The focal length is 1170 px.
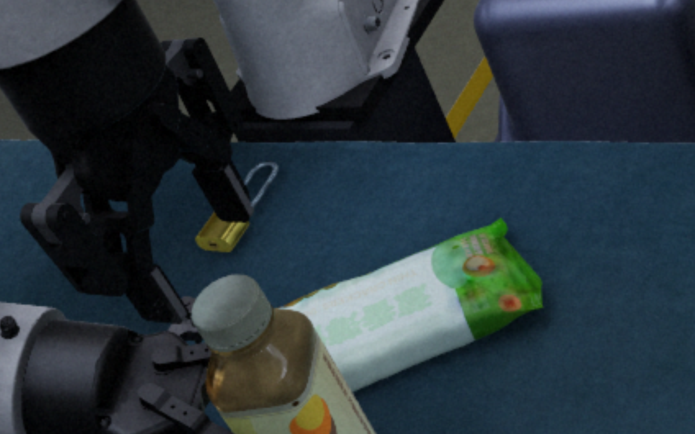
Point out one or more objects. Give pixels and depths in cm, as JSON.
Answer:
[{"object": "drink bottle", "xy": [259, 398], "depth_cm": 65.5}]

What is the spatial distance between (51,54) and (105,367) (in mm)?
249

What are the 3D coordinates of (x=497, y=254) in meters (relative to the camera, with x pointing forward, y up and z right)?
(0.837, -0.026, 0.106)

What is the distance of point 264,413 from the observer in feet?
2.181

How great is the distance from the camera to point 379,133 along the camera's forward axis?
3.623ft

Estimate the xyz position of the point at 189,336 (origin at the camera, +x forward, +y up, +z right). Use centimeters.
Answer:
(75.3, -7.5, -10.0)

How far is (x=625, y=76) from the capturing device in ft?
3.428

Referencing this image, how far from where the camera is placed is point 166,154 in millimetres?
587

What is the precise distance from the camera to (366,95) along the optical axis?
1059 millimetres

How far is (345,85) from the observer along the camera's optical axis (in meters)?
1.074

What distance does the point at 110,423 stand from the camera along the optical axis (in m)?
0.697

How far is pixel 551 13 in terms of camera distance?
1035 mm

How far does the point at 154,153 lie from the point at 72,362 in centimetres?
17.6

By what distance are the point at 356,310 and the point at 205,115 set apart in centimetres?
24.6

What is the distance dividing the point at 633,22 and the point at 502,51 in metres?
0.133
